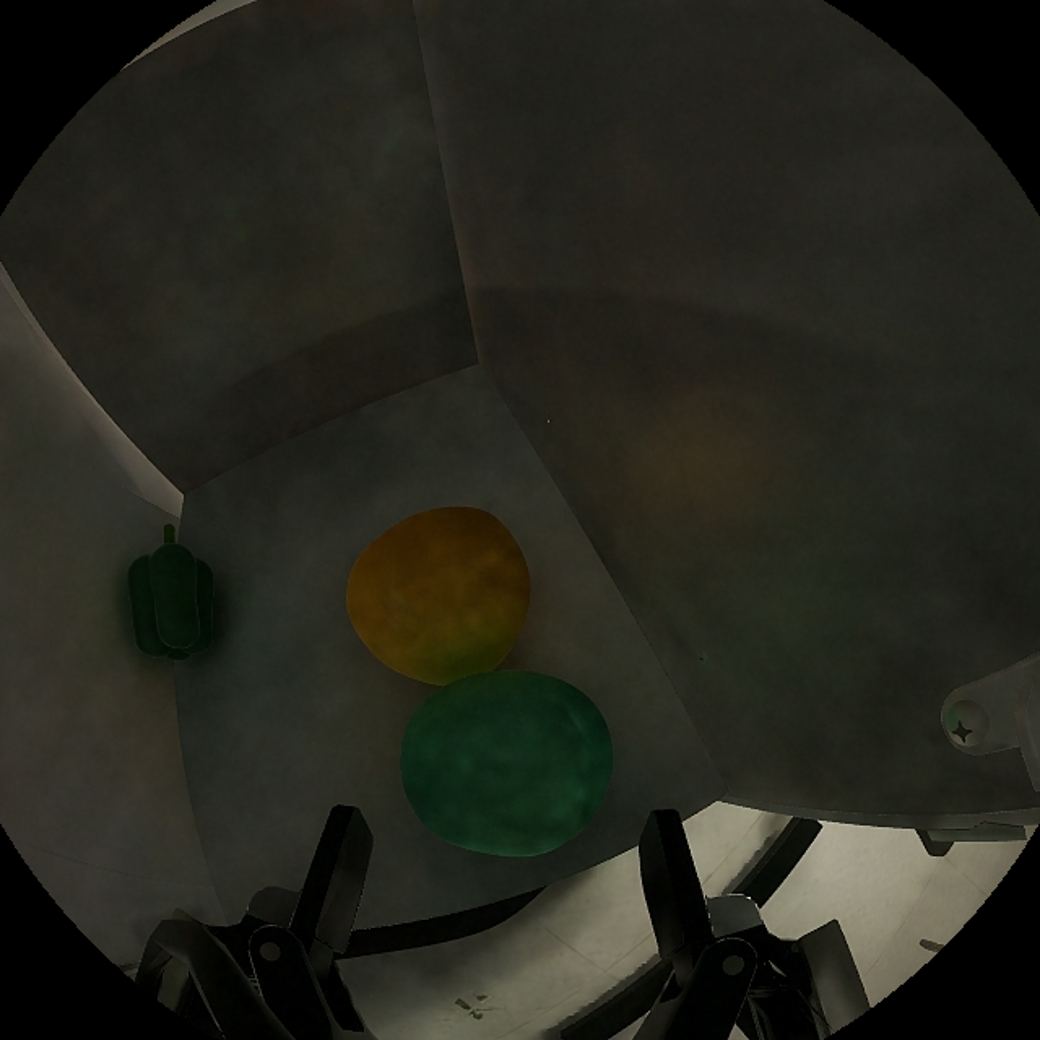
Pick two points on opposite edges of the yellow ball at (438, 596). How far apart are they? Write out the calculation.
Actual span ≈ 6.0 cm
Edges: (352, 623), (527, 569)
Apparent span = √((527 - 352)² + (623 - 569)²) = 183 px
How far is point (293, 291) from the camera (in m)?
0.174
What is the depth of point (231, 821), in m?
0.122
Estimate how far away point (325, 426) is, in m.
0.248
